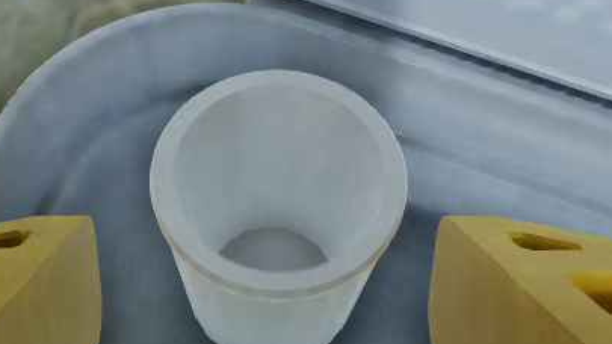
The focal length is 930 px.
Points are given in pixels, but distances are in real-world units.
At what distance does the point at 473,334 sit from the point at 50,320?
3.7cm

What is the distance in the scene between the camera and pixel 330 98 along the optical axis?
9.4 cm

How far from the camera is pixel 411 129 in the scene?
4.51 inches

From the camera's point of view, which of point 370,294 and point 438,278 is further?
point 370,294

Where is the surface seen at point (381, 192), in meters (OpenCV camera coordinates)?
(0.007, 0.002, 0.091)

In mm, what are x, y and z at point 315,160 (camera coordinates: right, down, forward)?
(1, -1, 104)

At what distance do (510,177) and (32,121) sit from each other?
0.056m

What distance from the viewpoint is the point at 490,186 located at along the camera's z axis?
0.115m

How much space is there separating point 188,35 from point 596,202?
5.2 centimetres

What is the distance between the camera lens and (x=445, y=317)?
0.093 m

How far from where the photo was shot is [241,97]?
0.095 meters

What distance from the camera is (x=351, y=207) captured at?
0.340 ft

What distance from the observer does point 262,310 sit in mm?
90

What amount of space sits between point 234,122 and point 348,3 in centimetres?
2.0

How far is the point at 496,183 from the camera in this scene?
0.115m

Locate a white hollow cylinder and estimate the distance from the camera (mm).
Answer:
(253, 242), 117 mm
